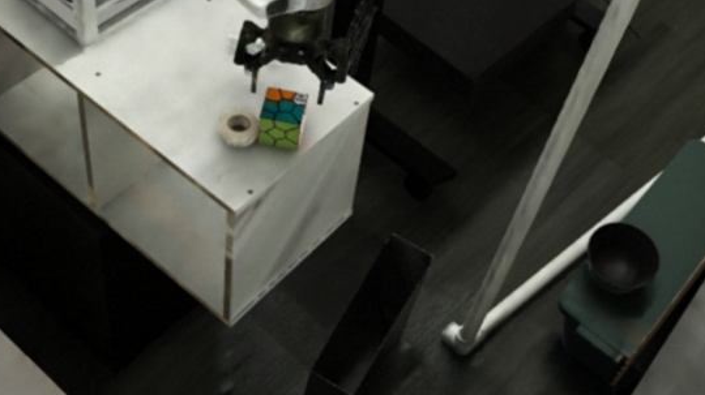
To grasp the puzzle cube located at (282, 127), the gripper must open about 6 centimetres.
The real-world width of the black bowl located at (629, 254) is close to 14 centimetres.
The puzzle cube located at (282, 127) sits 148 centimetres from the camera.
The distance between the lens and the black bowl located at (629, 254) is 223 centimetres.
